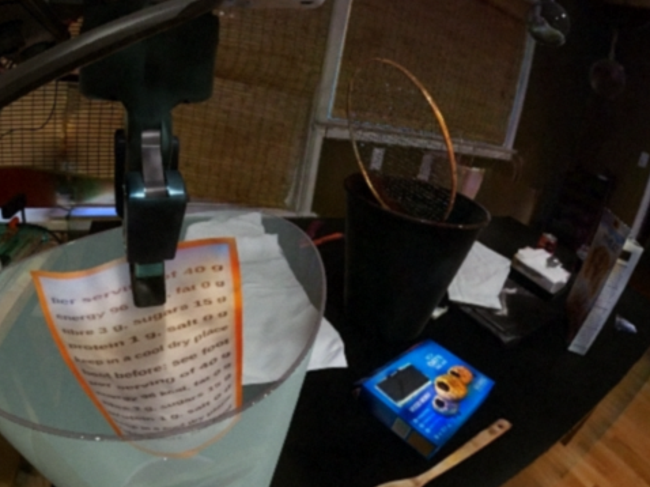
So how far away from us is the blue snack box @ (433,376) in this picture? Tell me briefly. -> The depth is 0.577 metres.
The black tray @ (541,293) from the flat black slab @ (477,321), distance? Tell me briefly. -> Straight line: 0.339 metres.
How much more depth does the flat black slab @ (477,321) have than the point at (423,223)? Tell me briefly. -> 0.239 metres, approximately.
Say the depth of the black tray @ (541,293). Tell me briefly. -> Roughly 0.964 metres.
Camera distance of the point at (136,89)? Tell me briefly. -> 0.145 metres, roughly.
Estimate the distance that separates the point at (603,339) and the blue snack box @ (433,376). Tell me briefly. -> Just about 0.609 metres.
From where this photo was taken, how far away is the point at (631,299)? Tell me briefly. -> 1.043 metres.
How much deeper does the point at (528,482) sit in the image than the point at (94,229)? Tell me briefly. -> 0.275 metres farther.
